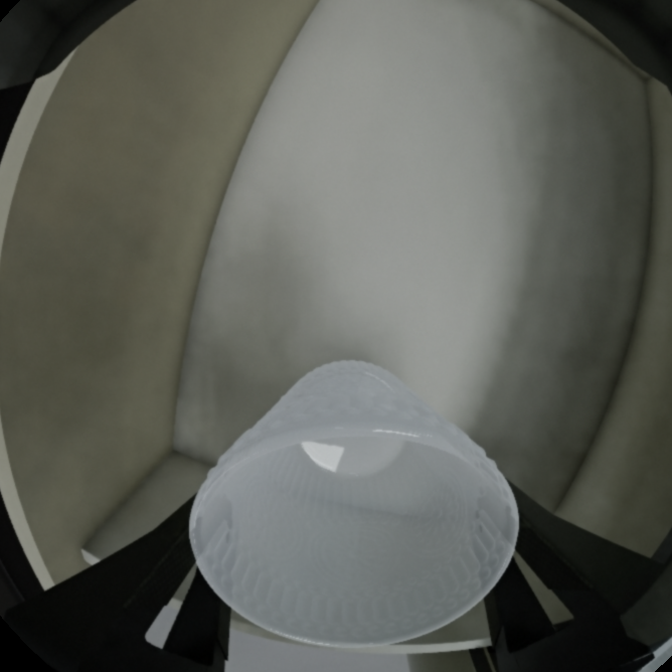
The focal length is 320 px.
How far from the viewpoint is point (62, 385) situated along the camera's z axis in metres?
0.087

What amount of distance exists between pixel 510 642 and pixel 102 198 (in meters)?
0.188

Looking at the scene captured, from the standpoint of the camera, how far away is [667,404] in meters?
0.137

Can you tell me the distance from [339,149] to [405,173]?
0.044 m

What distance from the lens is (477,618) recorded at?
4.65 inches

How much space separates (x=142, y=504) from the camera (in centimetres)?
14.7

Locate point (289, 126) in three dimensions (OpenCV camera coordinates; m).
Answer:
(-0.032, -0.134, 0.172)

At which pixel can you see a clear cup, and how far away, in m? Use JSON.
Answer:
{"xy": [366, 532], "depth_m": 0.111}

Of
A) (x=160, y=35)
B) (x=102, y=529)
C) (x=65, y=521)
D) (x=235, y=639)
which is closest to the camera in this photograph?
(x=160, y=35)

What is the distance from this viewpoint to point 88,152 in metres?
0.067

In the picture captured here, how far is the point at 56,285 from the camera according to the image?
0.246ft

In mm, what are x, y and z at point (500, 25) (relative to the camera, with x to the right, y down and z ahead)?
(134, -259, 148)

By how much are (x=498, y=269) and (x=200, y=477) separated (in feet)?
0.802

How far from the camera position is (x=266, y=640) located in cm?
55.0

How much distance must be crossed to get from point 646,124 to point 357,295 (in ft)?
1.138

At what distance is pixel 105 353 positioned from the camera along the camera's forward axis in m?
0.112

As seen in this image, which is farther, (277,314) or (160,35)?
(277,314)

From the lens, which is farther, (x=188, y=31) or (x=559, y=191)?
(x=559, y=191)
